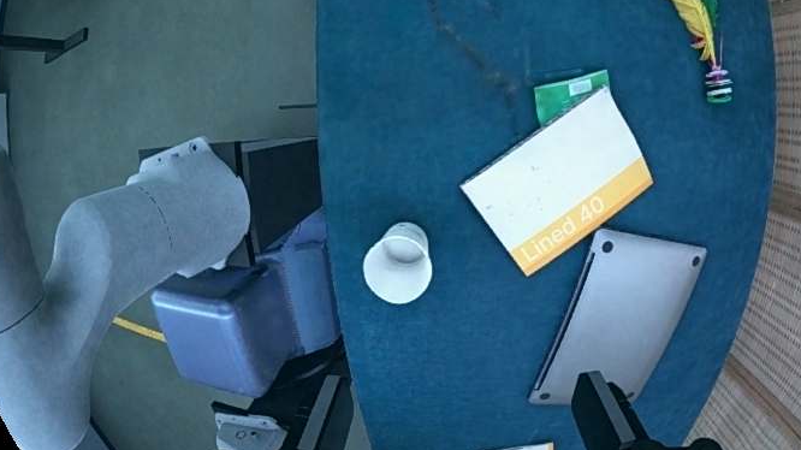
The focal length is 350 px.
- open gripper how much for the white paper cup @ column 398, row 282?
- 81mm
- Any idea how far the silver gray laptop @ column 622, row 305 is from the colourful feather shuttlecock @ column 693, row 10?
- 422mm
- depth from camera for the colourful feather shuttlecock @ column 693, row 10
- 344mm
